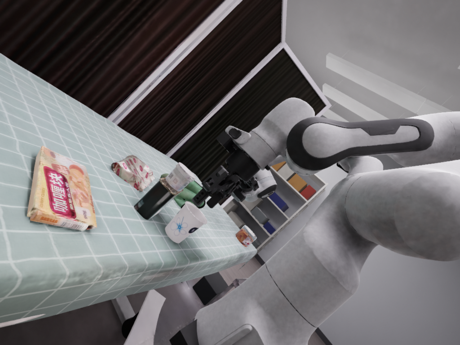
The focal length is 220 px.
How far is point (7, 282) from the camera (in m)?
0.209
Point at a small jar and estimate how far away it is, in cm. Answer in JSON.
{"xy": [173, 176], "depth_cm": 50.4}
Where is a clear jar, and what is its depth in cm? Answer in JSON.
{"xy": [248, 240], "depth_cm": 101.9}
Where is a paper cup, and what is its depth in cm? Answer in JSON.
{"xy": [180, 227], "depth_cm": 51.1}
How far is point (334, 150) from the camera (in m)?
0.387
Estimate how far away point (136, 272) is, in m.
0.366
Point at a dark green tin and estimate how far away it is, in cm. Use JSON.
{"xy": [146, 209], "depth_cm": 48.5}
